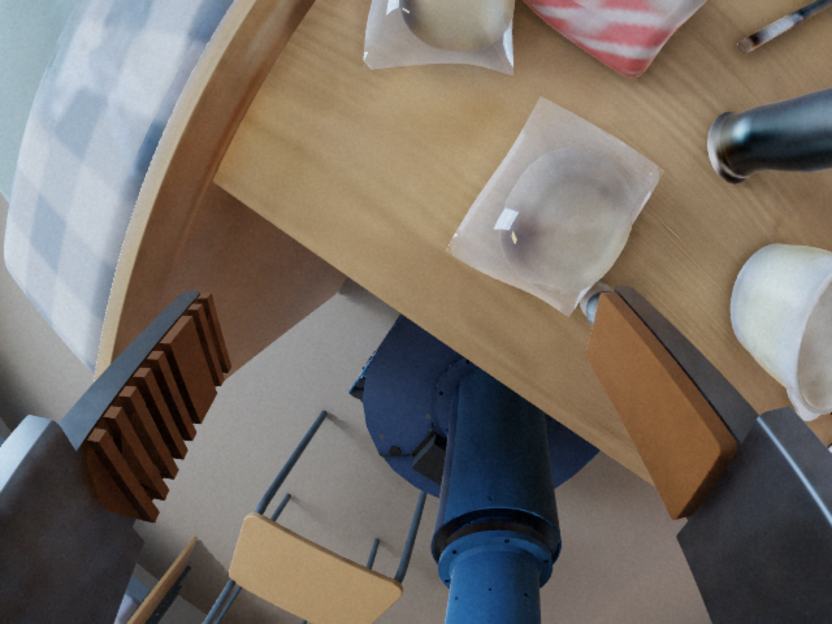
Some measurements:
> In the wrist view, how should the gripper be shifted to sit in line with the pen?
1) 22.3 centimetres right, 11.7 centimetres up
2) 22.3 centimetres left, 11.7 centimetres up
3) 22.3 centimetres right, 11.7 centimetres down
4) 22.3 centimetres left, 11.7 centimetres down
1) 22.3 centimetres right, 11.7 centimetres up
> how far in front of the tool tip is the dark cylinder, along the approach
1) 4.3 centimetres
2) 8.9 centimetres
2) 8.9 centimetres
> Report the distance the wrapped bun at (x=542, y=208) lies ahead of the fingertips along the gripper's heading.
1) 6.5 centimetres
2) 22.3 centimetres
3) 12.0 centimetres
4) 3.5 centimetres
3) 12.0 centimetres
> How far must the end effector travel sideways and vertically to aim directly at the spot at pixel (x=758, y=112)?
1) 17.7 centimetres left, 5.7 centimetres up
2) 17.7 centimetres left, 5.7 centimetres down
3) 17.7 centimetres right, 5.7 centimetres down
4) 17.7 centimetres right, 5.7 centimetres up
4) 17.7 centimetres right, 5.7 centimetres up
> how far should the hand go to the side and up or down to be in front of the dark cylinder
1) 17.2 centimetres right, 4.6 centimetres down
2) 17.2 centimetres left, 4.6 centimetres up
3) 17.2 centimetres left, 4.6 centimetres down
4) 17.2 centimetres right, 4.6 centimetres up
4) 17.2 centimetres right, 4.6 centimetres up
> What distance along the pointing axis separates the jaws from the pen?
1) 32.6 centimetres
2) 15.1 centimetres
2) 15.1 centimetres
